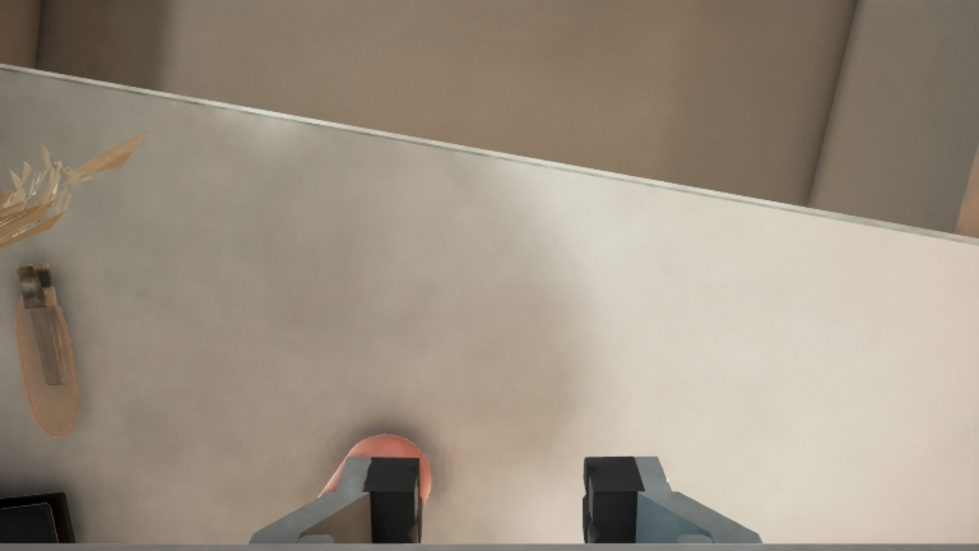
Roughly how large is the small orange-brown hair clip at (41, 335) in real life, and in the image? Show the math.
Actual span ≈ 5.8 cm
Endpoints: (30, 264), (59, 437)
Span in pixels = √((59 - 30)² + (437 - 264)²) = 175 px
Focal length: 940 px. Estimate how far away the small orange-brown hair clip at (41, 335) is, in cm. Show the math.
Distance = focal length · actual span / span in pixels = 940 · 5.8 / 175 = 31.2 cm
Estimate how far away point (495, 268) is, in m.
0.29
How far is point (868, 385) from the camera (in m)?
0.29
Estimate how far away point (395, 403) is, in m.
0.30
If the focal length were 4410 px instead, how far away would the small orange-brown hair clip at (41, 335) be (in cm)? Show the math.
Distance = focal length · actual span / span in pixels = 4410 · 5.8 / 175 = 146.2 cm
